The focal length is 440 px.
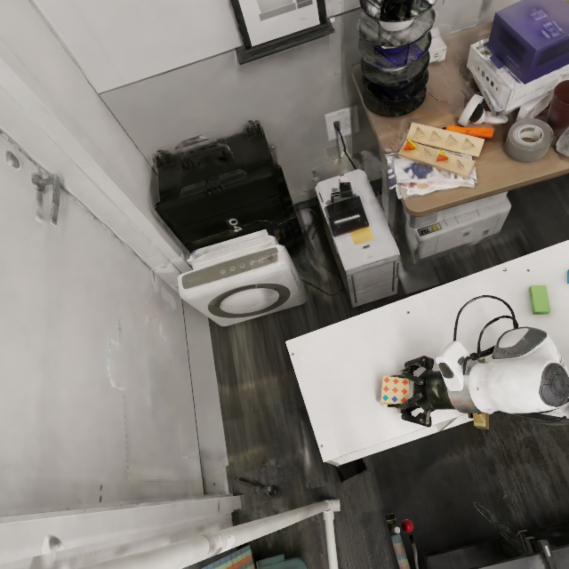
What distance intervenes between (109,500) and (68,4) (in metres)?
1.321

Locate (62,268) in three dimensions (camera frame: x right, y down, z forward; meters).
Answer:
(-0.609, -0.045, 1.212)

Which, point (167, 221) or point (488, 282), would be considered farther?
point (167, 221)

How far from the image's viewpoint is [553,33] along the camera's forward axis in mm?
1102

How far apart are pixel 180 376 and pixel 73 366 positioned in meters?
0.714

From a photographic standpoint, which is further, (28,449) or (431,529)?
(431,529)

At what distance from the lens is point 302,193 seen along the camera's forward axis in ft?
7.040

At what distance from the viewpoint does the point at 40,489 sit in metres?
0.917

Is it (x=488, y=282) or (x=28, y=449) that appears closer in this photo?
(x=28, y=449)

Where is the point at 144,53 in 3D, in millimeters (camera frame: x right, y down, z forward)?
(-431, -709, 1358)

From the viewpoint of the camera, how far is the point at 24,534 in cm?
67.7

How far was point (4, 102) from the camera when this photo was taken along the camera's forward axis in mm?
1035

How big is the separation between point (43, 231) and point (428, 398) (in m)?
1.035

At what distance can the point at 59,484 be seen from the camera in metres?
0.974

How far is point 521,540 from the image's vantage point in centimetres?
96.5

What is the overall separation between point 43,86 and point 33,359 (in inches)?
27.03

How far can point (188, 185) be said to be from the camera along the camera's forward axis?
5.427 feet
